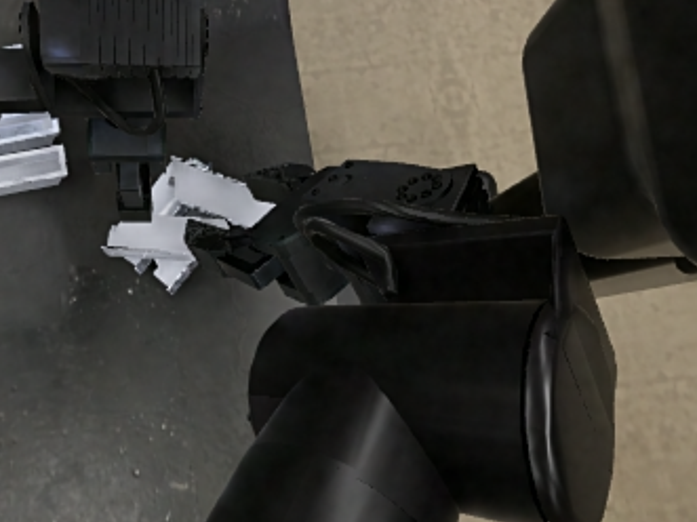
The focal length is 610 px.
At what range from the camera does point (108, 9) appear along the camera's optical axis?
0.290 metres

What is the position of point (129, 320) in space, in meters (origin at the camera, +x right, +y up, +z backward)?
(-0.234, -0.061, -0.606)

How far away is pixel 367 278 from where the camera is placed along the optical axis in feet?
1.112

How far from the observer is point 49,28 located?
0.283 m

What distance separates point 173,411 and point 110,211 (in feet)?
0.725

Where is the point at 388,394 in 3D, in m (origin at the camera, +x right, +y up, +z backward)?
(0.011, -0.045, -0.219)

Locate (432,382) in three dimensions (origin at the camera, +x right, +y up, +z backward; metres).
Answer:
(0.024, -0.039, -0.211)

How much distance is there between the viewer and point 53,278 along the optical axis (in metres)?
0.596

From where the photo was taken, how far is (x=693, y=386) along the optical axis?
177.3 cm

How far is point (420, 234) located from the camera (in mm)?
273

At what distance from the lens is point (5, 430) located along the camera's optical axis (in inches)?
22.21

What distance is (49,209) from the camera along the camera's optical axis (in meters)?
0.606

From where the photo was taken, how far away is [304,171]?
46.7 cm
